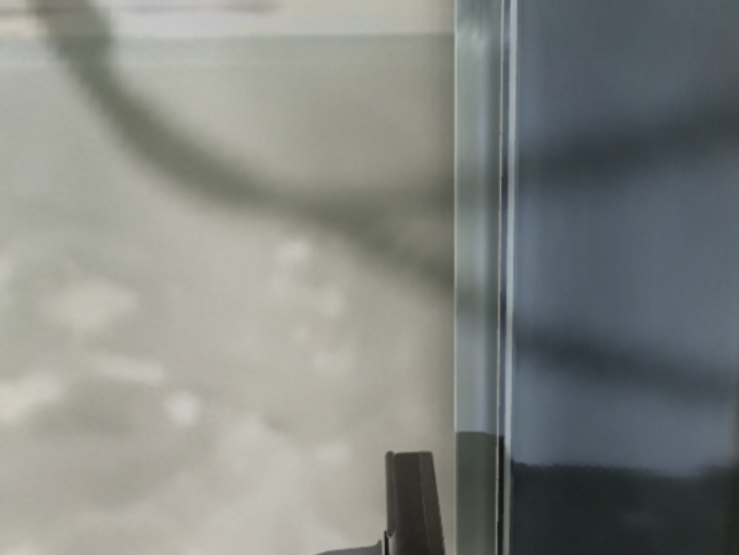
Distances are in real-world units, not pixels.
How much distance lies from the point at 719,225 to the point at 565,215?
0.072ft

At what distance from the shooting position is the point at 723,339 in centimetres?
15.8

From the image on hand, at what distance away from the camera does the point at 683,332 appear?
0.518 ft

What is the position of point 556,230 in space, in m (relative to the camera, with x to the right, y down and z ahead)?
(0.026, -0.007, 0.155)

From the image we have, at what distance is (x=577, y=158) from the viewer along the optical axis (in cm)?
15.2

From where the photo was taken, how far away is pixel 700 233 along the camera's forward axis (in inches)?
6.07

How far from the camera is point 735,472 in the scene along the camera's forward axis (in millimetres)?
163

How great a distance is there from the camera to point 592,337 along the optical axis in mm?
158

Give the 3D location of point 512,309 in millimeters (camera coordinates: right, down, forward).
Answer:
(21, 5, 158)

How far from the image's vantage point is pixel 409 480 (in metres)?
0.149

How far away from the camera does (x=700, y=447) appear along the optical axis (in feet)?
0.531

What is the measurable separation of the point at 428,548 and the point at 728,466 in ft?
0.186

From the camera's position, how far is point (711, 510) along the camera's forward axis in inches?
6.46

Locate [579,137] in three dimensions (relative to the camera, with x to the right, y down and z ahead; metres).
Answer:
(0.029, -0.019, 0.151)

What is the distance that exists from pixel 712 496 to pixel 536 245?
0.048 m
